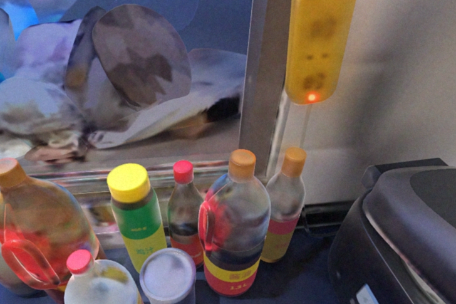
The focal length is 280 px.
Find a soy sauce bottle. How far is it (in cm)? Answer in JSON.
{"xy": [223, 237], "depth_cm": 36.1}
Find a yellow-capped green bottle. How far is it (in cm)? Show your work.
Location: (134, 224)
Endpoints: (121, 235), (162, 224)
Span in the image = sqrt((162 - 121)**2 + (235 - 224)**2) = 42 px
True span ~ 6.4 cm
Distance = focal length * true span / span in the image = 280 * 6.4 / 42 = 42.7 cm
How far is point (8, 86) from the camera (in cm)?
58.9
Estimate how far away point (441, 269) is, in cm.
29.1
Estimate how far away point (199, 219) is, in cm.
39.6
